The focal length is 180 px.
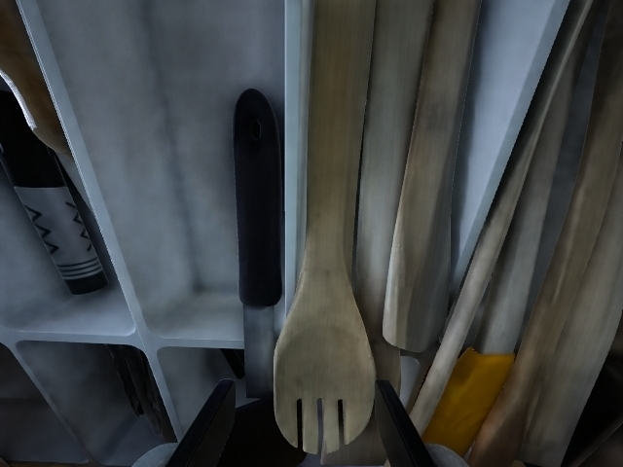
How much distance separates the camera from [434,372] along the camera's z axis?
0.322ft

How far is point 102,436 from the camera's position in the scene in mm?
179

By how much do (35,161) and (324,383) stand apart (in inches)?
8.64

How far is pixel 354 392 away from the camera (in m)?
0.11

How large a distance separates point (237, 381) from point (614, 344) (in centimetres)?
30.7

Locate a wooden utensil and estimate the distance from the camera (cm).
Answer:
[428, 227], 9.1 cm

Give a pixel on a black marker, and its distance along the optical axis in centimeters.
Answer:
(54, 220), 12.0 centimeters

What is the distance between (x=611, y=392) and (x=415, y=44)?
0.759 ft

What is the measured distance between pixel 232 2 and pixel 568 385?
29.0cm

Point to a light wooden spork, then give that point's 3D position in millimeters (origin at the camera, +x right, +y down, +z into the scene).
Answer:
(341, 68), at (14, -77, 84)

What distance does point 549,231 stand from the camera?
5.06 inches

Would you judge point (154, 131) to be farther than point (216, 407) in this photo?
Yes

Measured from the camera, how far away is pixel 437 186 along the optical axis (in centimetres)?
8.8

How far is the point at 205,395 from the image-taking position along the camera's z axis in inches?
7.16

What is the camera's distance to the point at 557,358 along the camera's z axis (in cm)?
10.7

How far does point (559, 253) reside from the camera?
94 mm

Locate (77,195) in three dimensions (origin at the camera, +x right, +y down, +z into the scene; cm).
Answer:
(-17.0, -2.8, 13.1)

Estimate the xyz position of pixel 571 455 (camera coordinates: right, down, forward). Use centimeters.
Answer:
(18.4, 15.7, 12.8)

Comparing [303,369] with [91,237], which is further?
[91,237]

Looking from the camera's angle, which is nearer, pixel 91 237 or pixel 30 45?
pixel 30 45
